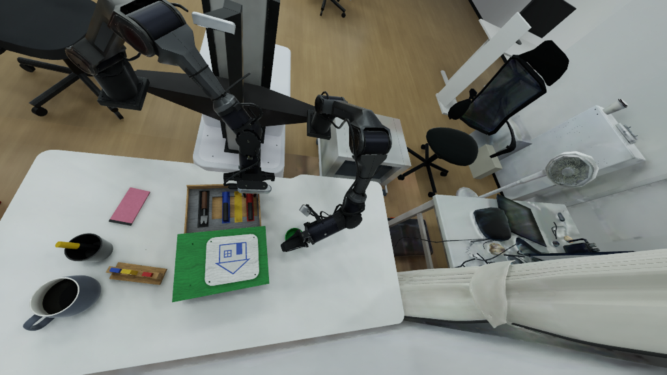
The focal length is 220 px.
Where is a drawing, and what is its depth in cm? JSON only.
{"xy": [225, 263], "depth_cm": 60.3}
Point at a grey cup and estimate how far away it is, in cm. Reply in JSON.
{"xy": [57, 302], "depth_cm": 51.5}
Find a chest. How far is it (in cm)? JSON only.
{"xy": [195, 285], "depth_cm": 56.4}
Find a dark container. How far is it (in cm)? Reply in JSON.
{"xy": [105, 249], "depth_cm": 58.3}
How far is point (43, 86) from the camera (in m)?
1.40
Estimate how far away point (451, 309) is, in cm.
67.0
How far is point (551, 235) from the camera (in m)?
1.47
